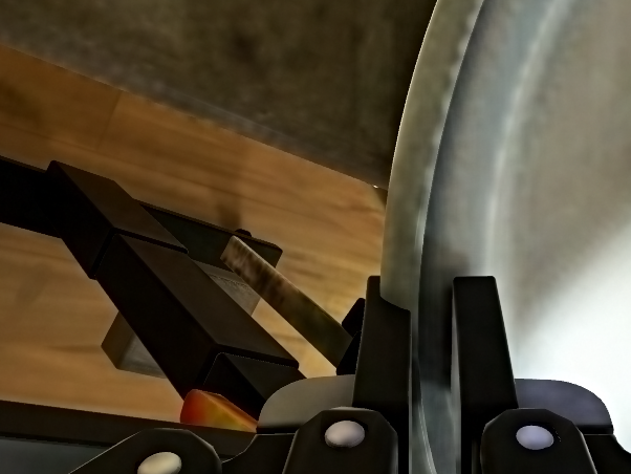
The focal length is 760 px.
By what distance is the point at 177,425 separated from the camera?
0.779ft

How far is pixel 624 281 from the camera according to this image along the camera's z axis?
0.177 m

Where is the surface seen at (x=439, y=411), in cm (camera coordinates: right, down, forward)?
(2.2, 3.0, 13.3)

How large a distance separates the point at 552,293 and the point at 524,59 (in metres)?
0.062

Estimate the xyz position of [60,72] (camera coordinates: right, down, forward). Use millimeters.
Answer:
(-315, -208, 988)

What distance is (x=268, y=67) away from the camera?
12.0cm

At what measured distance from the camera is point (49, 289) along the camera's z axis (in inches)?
42.58

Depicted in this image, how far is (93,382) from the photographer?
116.0 centimetres

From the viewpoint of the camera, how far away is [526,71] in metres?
0.126

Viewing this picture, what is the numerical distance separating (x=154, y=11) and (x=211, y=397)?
322 mm

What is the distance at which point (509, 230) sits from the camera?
0.488ft

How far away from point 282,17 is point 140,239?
644 mm

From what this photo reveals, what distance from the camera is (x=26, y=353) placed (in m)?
1.098

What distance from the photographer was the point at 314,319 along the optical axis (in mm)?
374

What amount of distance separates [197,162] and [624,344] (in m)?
0.973

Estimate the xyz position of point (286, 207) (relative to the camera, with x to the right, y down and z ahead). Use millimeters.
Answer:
(-42, -49, 1215)
